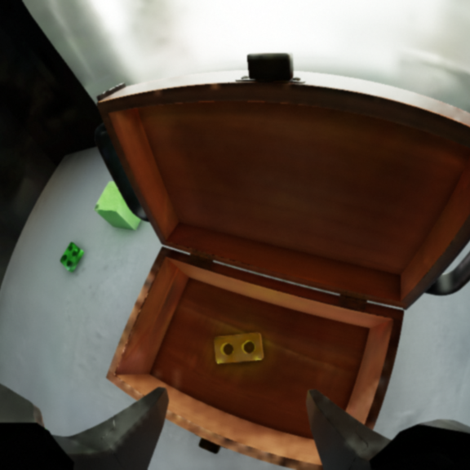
[request] In the image from the wrist camera, what shift lines the gripper up on the wooden box at (341, 195)?
(a) 6.1 centimetres to the left / 10.2 centimetres down
(b) 6.1 centimetres to the right / 10.2 centimetres down
(c) 6.1 centimetres to the right / 10.2 centimetres up
(d) 6.1 centimetres to the left / 10.2 centimetres up
[reply] c
[request] Does the yellow block at (236, 343) lie closer than 23 centimetres to the tips of the claw?
(a) No
(b) Yes
[reply] b
[request] What is the full left/right, up/down, forward/back move of the jaws toward the green block at (76, 254)?
(a) 26.1 centimetres to the right / 3.5 centimetres up / 21.1 centimetres forward
(b) 26.1 centimetres to the left / 3.5 centimetres up / 21.1 centimetres forward
(c) 26.1 centimetres to the left / 3.5 centimetres down / 21.1 centimetres forward
(d) 26.1 centimetres to the right / 3.5 centimetres down / 21.1 centimetres forward
[reply] b
